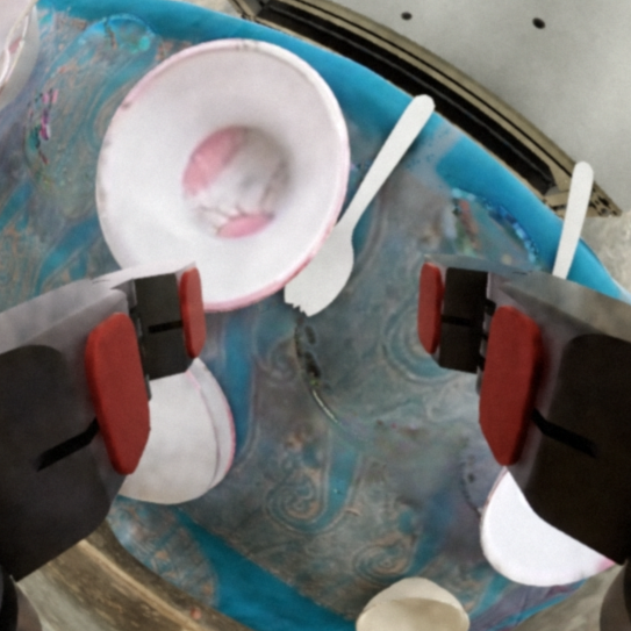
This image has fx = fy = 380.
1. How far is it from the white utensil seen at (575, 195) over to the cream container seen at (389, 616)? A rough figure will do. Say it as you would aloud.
Fifteen inches
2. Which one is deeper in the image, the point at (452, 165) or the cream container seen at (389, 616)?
The cream container seen at (389, 616)
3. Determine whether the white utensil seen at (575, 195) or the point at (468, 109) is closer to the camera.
The white utensil seen at (575, 195)
